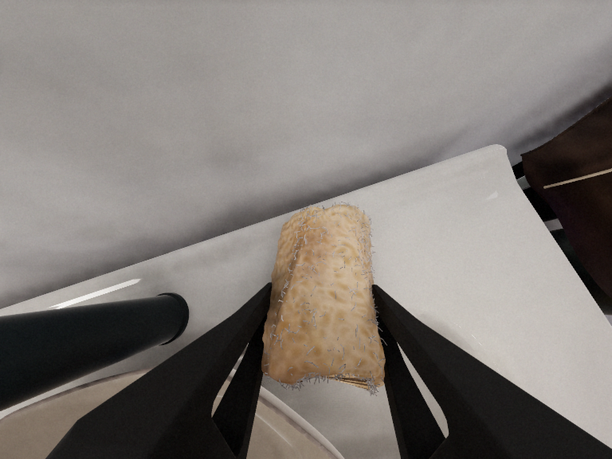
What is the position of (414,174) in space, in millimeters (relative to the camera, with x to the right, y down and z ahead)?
(102, -51, 177)

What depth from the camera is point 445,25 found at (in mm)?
95

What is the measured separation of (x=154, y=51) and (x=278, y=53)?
1.94 inches

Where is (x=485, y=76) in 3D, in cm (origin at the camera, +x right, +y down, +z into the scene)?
(12.8, -10.9, 13.5)

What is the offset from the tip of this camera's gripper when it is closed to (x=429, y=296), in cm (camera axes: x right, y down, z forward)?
(9.7, 2.2, 5.5)

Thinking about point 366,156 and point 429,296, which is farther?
point 366,156

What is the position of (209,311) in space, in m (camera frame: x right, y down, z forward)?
(-0.091, 0.078, 0.179)

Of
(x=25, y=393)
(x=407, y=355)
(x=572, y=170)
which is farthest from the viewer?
(x=572, y=170)

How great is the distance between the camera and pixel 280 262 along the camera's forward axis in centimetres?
10.2

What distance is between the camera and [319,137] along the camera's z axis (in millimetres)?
146

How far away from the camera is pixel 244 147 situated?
13.3 cm

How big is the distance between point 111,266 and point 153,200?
0.22 metres

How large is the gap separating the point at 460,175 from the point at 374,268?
120mm

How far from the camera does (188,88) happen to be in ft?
0.29

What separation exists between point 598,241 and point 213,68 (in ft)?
1.40

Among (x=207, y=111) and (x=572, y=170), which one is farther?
(x=572, y=170)

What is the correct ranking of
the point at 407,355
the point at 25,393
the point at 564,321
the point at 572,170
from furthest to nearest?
the point at 572,170
the point at 564,321
the point at 25,393
the point at 407,355

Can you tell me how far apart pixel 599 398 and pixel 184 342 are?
0.32 m

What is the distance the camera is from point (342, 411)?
0.808 ft

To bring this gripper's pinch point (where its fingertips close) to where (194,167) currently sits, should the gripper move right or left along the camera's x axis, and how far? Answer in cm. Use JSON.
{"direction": "left", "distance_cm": 9.0}

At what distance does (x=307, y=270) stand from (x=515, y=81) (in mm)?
222

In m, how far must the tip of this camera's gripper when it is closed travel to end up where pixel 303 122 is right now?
0.11

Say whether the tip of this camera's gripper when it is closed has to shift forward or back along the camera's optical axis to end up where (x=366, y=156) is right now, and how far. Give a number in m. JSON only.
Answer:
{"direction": "forward", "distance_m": 0.086}

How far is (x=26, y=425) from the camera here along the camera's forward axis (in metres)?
0.13

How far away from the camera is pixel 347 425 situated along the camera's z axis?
24.2 cm

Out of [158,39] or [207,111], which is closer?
[158,39]

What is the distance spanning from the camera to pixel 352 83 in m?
0.11
